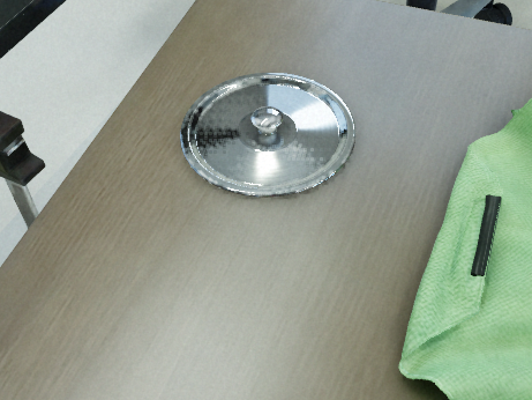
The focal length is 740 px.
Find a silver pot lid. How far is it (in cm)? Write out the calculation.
Location: (275, 116)
Opposite edges: (180, 135), (355, 135)
Span in pixels = 355 − 180 = 175 px
Physical span ≈ 9.7 cm
Distance = focal length × physical span ÷ span in pixels = 740 × 9.7 ÷ 175 = 41.0 cm
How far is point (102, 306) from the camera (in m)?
0.353
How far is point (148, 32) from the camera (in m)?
1.648
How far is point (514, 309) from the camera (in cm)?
32.8
